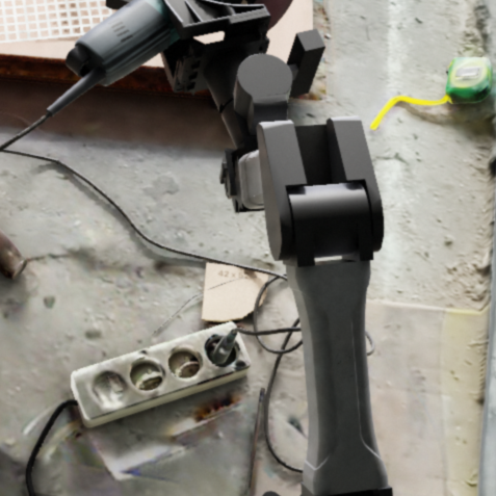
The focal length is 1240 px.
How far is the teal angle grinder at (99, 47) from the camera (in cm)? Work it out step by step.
Real span ≈ 6.2 cm
Edge pixels: (88, 30), (120, 78)
Apparent span = √((120 - 88)² + (78 - 30)²) = 58 px
Depth = focal length × real span / apparent span = 1240 × 6.2 / 58 = 132.6 cm
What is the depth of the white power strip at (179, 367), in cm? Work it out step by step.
Real span ≈ 20.0 cm
Edge pixels: (77, 401), (244, 346)
Apparent span = √((244 - 77)² + (401 - 346)²) = 176 px
Depth = focal length × real span / apparent span = 1240 × 20.0 / 176 = 140.9 cm
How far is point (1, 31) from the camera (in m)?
1.575
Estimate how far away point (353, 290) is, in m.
1.040
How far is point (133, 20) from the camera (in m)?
1.342
